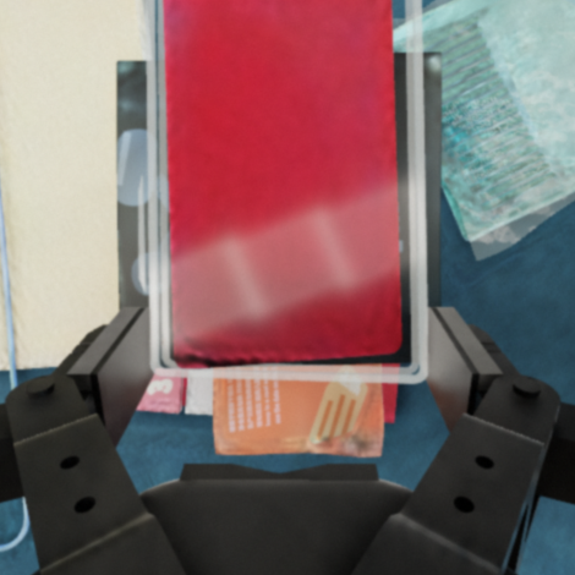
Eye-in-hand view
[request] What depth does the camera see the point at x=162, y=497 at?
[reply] The estimated depth of the point at x=162, y=497 from the camera is 69 millimetres.
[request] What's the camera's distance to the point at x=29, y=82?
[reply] The point at x=29, y=82 appears at a camera distance of 294 millimetres.
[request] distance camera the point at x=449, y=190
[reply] The estimated depth of the point at x=449, y=190 from the camera is 294 millimetres.
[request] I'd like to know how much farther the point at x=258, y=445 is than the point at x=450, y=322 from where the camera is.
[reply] In this image, the point at x=258, y=445 is behind the point at x=450, y=322 by roughly 118 millimetres.
